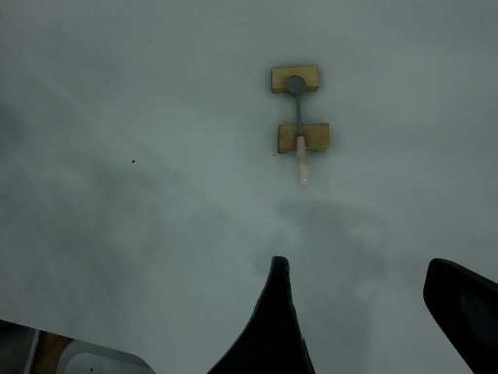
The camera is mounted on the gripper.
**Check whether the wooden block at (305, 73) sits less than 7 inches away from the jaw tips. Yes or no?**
No.

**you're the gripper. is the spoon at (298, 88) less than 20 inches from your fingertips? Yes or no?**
Yes.

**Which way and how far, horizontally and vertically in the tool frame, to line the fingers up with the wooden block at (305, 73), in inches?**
Right 0.9 inches, up 4.6 inches.

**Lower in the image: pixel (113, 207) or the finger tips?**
The finger tips.

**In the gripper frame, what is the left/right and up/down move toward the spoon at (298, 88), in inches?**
Right 0.4 inches, up 3.9 inches.

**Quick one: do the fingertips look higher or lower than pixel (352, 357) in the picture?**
Higher.

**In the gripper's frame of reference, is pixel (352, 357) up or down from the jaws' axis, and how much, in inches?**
Down 8.3 inches.

